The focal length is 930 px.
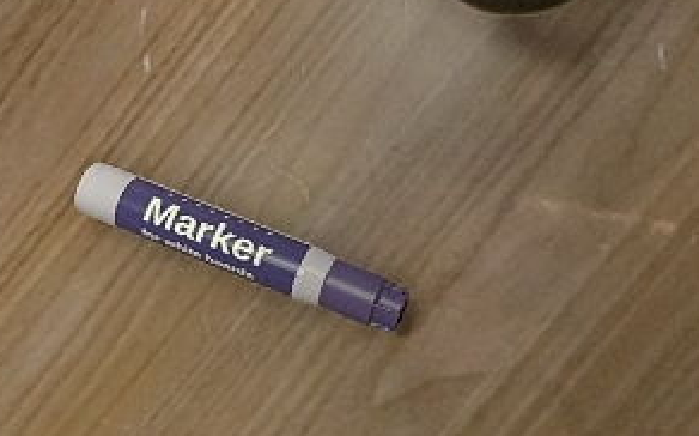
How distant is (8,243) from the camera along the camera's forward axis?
351mm

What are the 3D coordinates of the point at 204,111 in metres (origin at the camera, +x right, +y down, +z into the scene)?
(-0.052, -0.039, 0.335)

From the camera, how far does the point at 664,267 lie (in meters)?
0.30

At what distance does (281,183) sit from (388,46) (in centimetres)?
6.1

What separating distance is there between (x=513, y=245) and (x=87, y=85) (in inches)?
6.55

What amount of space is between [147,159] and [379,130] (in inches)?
3.39

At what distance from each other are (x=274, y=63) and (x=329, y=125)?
0.100 ft

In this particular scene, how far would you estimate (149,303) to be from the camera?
0.34 metres

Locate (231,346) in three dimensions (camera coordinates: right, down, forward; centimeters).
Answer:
(-4.1, 4.4, 33.3)

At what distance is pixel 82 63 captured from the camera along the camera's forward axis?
345 millimetres

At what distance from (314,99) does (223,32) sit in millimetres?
42

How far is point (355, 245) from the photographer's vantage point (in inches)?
12.77

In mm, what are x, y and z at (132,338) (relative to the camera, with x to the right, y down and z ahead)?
(-77, 43, 341)

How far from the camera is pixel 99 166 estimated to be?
12.93 inches

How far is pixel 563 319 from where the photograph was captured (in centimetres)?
31.0

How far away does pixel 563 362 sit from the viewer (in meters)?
0.31

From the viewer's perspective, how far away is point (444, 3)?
1.042 feet
